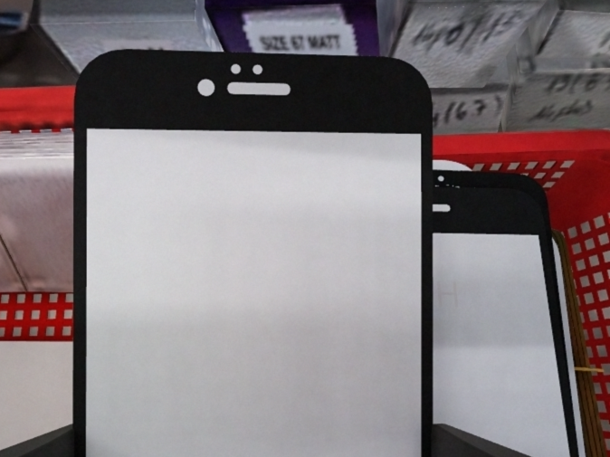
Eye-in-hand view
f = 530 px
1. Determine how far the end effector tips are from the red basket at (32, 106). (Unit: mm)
154 mm
